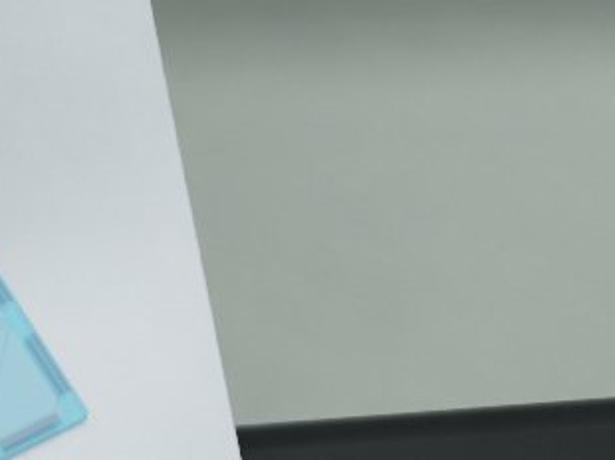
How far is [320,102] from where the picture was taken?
111.07 inches

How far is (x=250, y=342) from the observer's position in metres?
2.757

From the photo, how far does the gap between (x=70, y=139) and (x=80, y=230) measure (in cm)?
3.2

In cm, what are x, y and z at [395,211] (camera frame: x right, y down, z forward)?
(4.1, -0.9, 280.6)

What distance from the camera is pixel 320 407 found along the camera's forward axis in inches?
108.31

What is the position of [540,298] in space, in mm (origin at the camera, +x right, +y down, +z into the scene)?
(107, 31, 2805)

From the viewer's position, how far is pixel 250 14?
2.832m

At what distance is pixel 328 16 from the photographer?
9.326 feet

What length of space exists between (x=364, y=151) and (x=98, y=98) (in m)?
0.897

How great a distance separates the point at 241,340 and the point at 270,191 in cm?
7.8

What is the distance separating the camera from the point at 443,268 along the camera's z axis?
2.799m

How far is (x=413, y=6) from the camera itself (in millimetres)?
2857

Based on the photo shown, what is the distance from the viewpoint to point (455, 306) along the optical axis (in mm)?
2792

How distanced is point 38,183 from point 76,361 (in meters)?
0.062

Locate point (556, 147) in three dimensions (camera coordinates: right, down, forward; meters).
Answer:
(0.116, -0.038, 2.843)

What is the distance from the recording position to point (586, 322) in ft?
9.205
